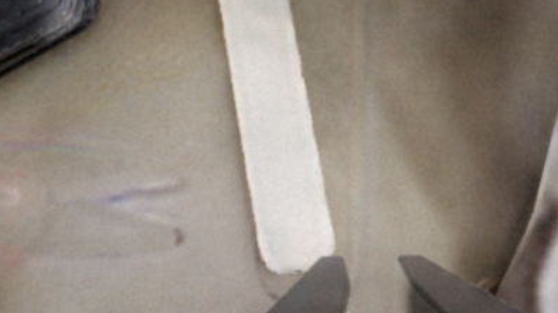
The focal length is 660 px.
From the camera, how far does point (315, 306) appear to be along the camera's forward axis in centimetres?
8.2

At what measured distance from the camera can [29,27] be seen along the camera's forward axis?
0.15 metres

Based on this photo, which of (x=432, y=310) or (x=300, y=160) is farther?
(x=300, y=160)

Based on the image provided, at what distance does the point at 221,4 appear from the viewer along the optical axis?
0.17m

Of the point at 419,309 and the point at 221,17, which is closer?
the point at 419,309

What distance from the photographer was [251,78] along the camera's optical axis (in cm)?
16.5

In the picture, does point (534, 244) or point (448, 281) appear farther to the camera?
point (534, 244)

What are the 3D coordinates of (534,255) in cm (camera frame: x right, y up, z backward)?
(5.0, -1.9, -12.7)

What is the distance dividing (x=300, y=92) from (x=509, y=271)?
6.5cm

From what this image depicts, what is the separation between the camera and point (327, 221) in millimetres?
156

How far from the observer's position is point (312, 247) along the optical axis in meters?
0.15

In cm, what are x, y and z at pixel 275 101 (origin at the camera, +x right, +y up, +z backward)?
(-0.1, 1.4, -16.3)

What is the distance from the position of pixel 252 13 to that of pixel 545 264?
92 millimetres

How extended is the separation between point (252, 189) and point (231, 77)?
2.9 cm

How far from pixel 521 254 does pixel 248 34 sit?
8.4 cm

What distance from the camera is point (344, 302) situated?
0.08 m

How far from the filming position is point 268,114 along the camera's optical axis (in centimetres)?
16.2
